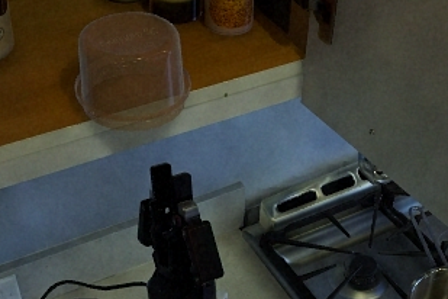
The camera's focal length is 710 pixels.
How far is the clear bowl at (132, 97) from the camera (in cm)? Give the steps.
Physical span: about 12.0 cm
Edge pixels: (132, 11), (132, 130)
Apparent span = 130 - 11 = 119 px
Depth = focal length * physical span / apparent span = 710 * 12.0 / 119 = 71.6 cm
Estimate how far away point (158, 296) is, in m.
0.741
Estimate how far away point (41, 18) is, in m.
0.862
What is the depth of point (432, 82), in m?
0.636
